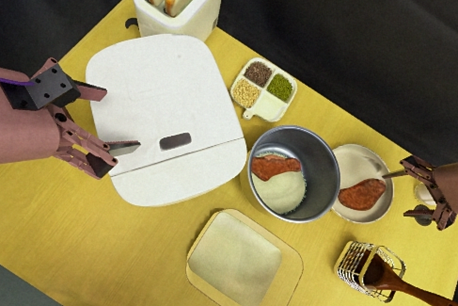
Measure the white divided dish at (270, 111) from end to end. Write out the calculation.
True size ≈ 16.3 cm
Edges: (237, 76), (286, 110)
Size in the image = √((286 − 237)² + (110 − 76)²) = 60 px
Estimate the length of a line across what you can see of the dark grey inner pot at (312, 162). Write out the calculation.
True size ≈ 20.7 cm
Edges: (275, 217), (309, 130)
Size in the image = √((309 − 275)² + (217 − 130)²) = 93 px
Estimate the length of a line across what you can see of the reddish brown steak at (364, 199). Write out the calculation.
True size ≈ 7.2 cm
Edges: (358, 183), (368, 209)
Size in the image = √((368 − 358)² + (209 − 183)²) = 28 px
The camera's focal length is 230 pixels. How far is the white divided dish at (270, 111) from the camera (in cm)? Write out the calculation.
Depth = focal length × true size ÷ size in the image = 230 × 16.3 ÷ 60 = 62.5 cm
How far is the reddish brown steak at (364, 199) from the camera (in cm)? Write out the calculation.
Depth = focal length × true size ÷ size in the image = 230 × 7.2 ÷ 28 = 59.1 cm
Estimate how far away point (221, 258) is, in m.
0.505
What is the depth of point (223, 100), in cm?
42.3
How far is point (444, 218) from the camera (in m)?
0.419
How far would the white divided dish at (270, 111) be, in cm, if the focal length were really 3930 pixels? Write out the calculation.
Depth = focal length × true size ÷ size in the image = 3930 × 16.3 ÷ 60 = 1067.7 cm
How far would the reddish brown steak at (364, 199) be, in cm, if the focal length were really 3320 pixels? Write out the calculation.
Depth = focal length × true size ÷ size in the image = 3320 × 7.2 ÷ 28 = 853.7 cm
